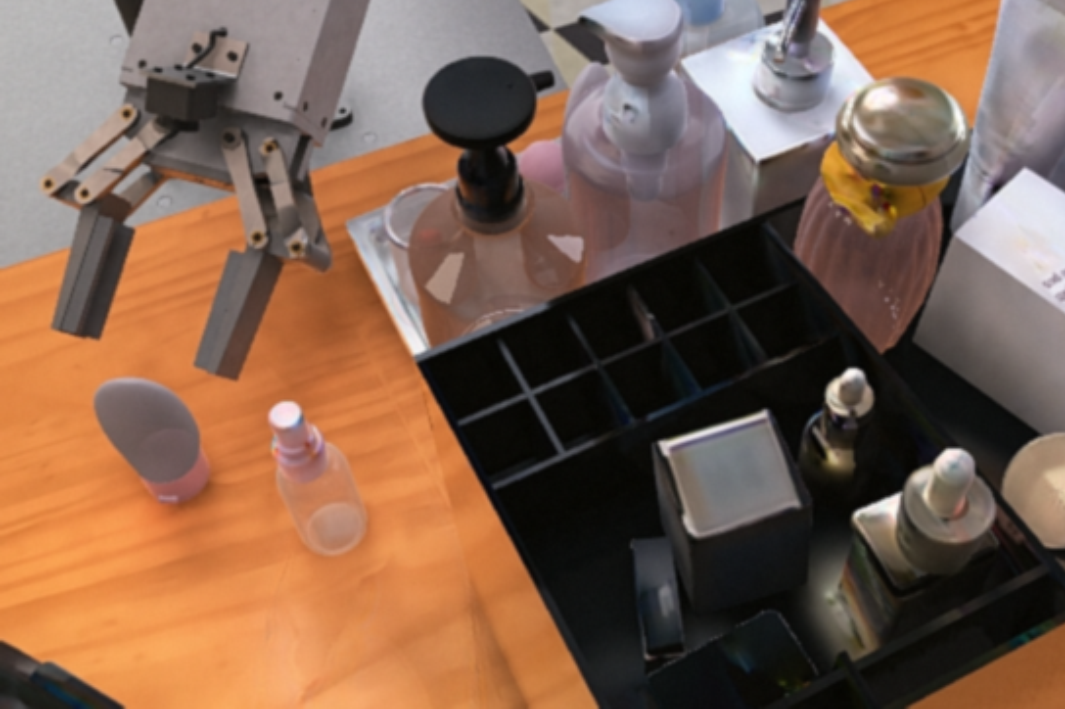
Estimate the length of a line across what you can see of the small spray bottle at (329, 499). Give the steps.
True size ~ 3.2 cm
Endpoints: (292, 519), (355, 487)
Apparent size = sqrt((355 - 292)**2 + (519 - 487)**2) = 71 px
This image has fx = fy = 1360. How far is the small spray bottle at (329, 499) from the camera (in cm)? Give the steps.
Depth = focal length * true size / apparent size = 1360 * 3.2 / 71 = 61.3 cm
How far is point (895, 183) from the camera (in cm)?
44.4
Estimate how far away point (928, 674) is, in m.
0.440
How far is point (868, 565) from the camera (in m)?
0.437
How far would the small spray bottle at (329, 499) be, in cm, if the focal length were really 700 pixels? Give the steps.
Depth = focal length * true size / apparent size = 700 * 3.2 / 71 = 31.5 cm
